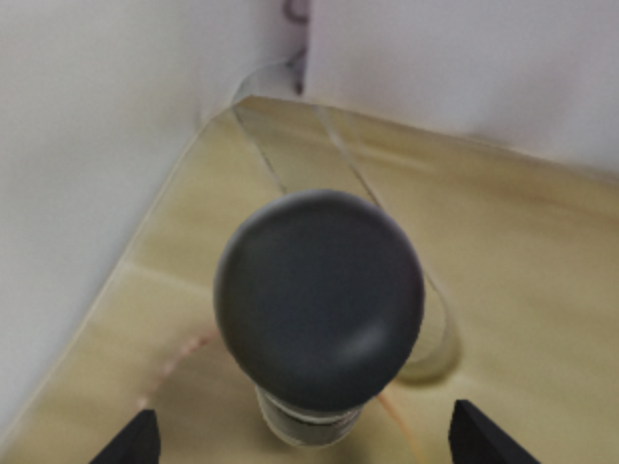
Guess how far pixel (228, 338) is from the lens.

0.089 m.

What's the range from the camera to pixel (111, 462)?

0.097 m.

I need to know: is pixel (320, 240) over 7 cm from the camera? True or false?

True.

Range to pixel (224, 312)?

0.091 m.

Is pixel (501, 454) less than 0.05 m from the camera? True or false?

False.

